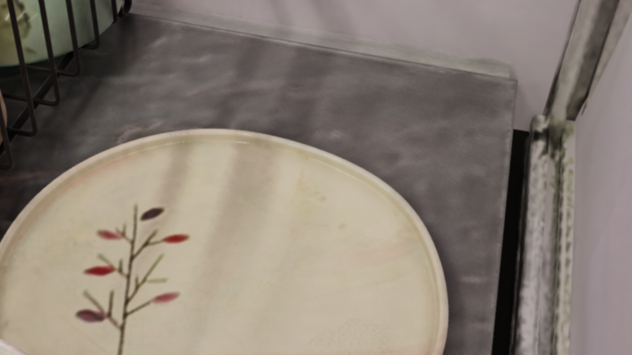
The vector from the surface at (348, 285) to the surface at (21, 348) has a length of 15.0 cm.
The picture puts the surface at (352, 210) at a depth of 48.9 cm.
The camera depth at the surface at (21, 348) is 41.8 cm.
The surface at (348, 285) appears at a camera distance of 45.8 cm.
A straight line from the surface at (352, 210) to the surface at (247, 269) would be 6.4 cm long.
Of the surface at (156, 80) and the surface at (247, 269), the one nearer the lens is the surface at (247, 269).
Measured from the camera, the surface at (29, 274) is 44.8 cm away.
